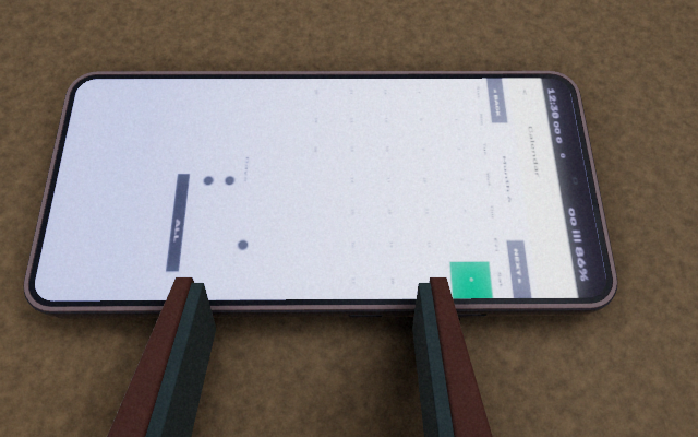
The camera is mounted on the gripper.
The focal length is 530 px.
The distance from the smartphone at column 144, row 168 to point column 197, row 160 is 16 mm.
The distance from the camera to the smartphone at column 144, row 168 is 158 mm.
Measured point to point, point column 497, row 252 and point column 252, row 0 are 129 mm apart.
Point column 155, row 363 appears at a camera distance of 114 mm.
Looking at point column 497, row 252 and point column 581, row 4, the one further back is point column 581, row 4.
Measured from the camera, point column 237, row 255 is 148 mm away.
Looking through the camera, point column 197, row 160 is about 159 mm away.
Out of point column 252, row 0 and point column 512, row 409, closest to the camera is point column 512, row 409.
